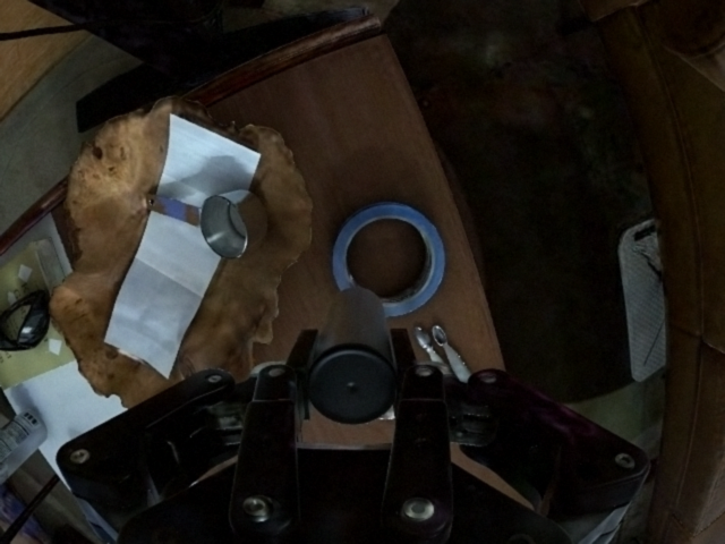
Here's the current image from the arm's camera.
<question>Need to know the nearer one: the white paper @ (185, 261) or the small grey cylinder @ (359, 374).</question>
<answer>The small grey cylinder is nearer.</answer>
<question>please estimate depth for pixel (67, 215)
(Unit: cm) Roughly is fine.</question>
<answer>It's roughly 26 cm from the lens.</answer>
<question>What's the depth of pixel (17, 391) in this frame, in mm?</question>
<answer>357 mm.</answer>
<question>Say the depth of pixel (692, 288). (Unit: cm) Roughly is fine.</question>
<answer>I'd say 52 cm.</answer>
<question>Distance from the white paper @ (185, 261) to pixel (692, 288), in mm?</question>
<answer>About 833 mm apart.</answer>
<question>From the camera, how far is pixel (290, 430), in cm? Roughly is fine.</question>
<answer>7 cm or so.</answer>
